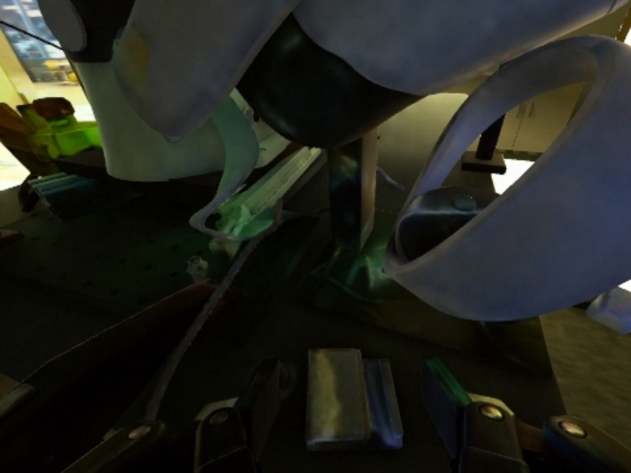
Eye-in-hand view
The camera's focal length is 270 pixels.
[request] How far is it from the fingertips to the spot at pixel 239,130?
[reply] 15.6 centimetres
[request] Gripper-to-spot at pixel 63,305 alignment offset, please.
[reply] 19.9 centimetres left, 1.5 centimetres up
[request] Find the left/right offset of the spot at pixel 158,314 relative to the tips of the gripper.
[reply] 9.6 centimetres left
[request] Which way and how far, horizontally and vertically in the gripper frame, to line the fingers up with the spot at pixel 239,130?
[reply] 7.0 centimetres left, 13.2 centimetres up
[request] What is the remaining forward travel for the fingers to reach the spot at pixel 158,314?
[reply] 0.8 centimetres
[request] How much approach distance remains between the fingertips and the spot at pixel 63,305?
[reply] 6.1 centimetres
